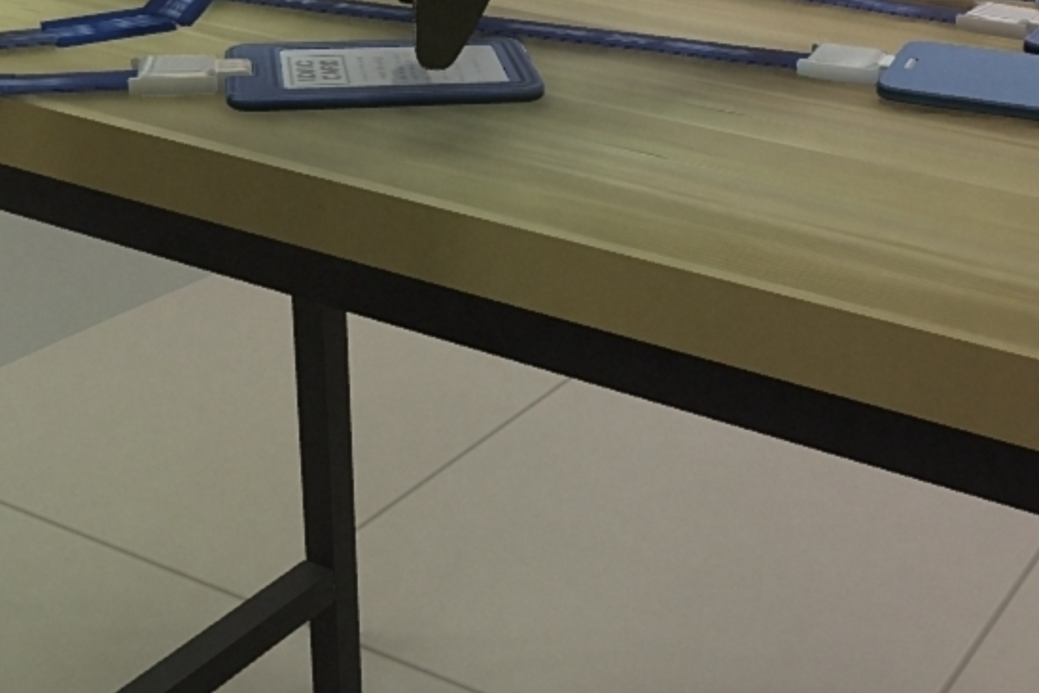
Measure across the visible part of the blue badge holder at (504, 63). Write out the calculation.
Actual size ≈ 10.9 cm
Edge pixels: (225, 78), (535, 70)
Size in pixels = √((535 - 225)² + (78 - 70)²) = 310 px
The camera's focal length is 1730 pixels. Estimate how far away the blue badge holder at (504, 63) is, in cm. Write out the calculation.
Distance from the camera = focal length · actual size / size in pixels = 1730 · 10.9 / 310 = 60.8 cm
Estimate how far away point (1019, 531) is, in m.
1.78
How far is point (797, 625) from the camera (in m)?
1.61
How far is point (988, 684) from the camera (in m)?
1.54
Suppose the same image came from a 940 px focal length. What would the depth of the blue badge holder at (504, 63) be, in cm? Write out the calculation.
Distance from the camera = focal length · actual size / size in pixels = 940 · 10.9 / 310 = 33.1 cm
